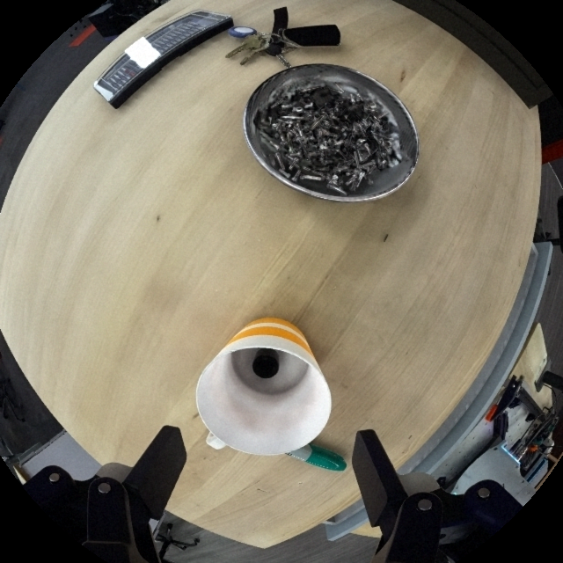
The camera sees the black curved slab at pixel column 123, row 80 at a depth of 15.5cm.
The camera sees the surface at column 259, row 339 at a depth of 11.4cm.
The camera sees the surface at column 443, row 192 at a depth of 18.1cm.
The camera sees the surface at column 354, row 492 at a depth of 19.6cm.
The camera sees the surface at column 84, row 411 at a depth of 19.5cm.
